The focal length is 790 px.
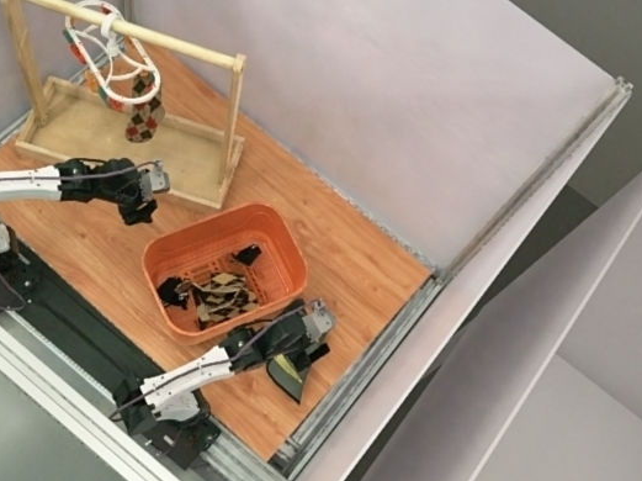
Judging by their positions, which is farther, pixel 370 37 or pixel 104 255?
pixel 104 255

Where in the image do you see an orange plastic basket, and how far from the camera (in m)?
[212, 248], 2.134 m

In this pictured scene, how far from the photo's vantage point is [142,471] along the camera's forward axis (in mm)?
948

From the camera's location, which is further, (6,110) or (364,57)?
(6,110)

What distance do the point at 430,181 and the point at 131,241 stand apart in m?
0.808

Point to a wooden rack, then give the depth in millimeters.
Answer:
(68, 106), 2222 millimeters

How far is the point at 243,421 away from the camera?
1970 mm

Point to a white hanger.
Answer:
[74,42]

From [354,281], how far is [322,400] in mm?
343

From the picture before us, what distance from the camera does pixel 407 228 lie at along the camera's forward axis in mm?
2228

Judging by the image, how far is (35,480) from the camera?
1.822 metres

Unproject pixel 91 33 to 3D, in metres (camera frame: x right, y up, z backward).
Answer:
(-0.656, 0.590, -2.256)

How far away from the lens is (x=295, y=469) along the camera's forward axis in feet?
6.509

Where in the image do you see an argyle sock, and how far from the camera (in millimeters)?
(189, 285), 2038 millimeters

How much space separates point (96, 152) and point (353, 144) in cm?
71.3

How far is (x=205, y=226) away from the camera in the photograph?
2.009 metres

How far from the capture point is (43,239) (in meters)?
2.060

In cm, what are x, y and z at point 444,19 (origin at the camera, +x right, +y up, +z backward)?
(24.6, 44.1, -158.0)

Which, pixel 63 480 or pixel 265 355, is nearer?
pixel 265 355

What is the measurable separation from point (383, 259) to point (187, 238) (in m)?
0.562

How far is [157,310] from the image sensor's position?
6.700ft
